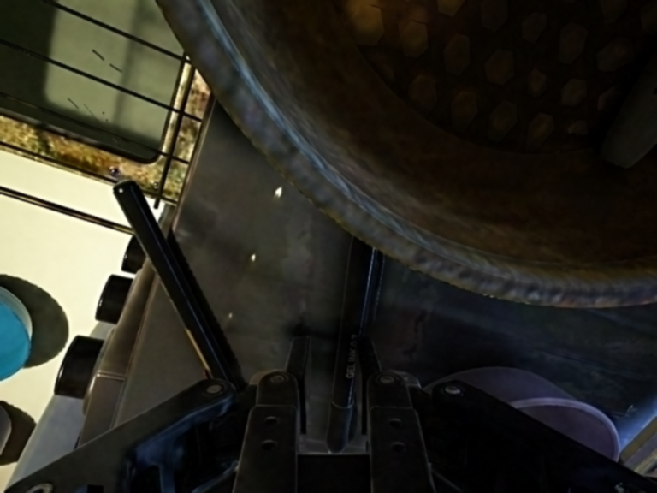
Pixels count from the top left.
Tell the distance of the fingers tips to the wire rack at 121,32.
around 19.3 centimetres
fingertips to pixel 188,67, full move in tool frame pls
9.8 centimetres to the left, 15.0 centimetres up, 14.0 centimetres forward
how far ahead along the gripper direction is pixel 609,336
around 4.0 centimetres
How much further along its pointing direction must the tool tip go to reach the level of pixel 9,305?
around 20.9 centimetres
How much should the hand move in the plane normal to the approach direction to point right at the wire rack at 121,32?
10.7 centimetres to the left, 14.7 centimetres up
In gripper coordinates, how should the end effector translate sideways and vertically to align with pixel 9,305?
29.6 centimetres to the left, 4.1 centimetres down
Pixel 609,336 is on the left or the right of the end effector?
right
